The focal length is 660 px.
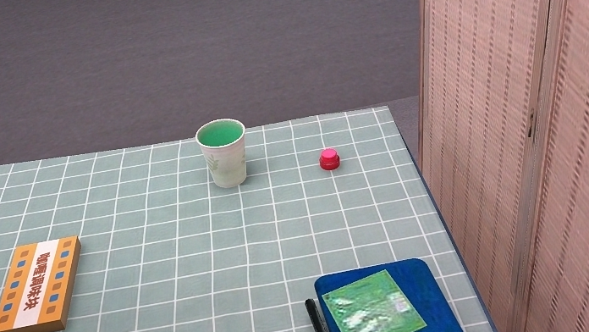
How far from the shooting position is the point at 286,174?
3.324 ft

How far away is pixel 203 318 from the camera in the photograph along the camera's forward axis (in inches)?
31.78

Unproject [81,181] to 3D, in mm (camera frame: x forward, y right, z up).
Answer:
(1062, -342, -25)

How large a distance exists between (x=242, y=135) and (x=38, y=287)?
0.341 m

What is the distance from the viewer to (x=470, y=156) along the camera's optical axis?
1.003m

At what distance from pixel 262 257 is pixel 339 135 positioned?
28.7cm

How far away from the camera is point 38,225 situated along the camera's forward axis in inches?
38.83

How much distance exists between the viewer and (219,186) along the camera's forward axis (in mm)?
1009

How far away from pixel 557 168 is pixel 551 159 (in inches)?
0.53

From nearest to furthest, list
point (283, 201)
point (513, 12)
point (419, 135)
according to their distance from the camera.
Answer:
1. point (513, 12)
2. point (283, 201)
3. point (419, 135)

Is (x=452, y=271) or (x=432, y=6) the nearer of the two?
(x=452, y=271)

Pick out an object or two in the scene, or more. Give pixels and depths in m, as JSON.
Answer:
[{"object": "green rectangle", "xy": [355, 307], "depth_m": 0.733}, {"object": "blue case", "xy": [417, 277], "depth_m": 0.761}, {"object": "white cup", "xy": [223, 144], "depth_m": 1.022}]

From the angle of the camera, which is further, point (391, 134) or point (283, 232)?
point (391, 134)

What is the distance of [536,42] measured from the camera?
66.6cm

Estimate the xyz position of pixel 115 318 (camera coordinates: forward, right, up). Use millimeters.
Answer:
(824, -223, -189)

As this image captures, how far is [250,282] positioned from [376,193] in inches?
9.16

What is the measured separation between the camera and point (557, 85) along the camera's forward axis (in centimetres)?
64.0

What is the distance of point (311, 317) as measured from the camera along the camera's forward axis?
2.464 feet
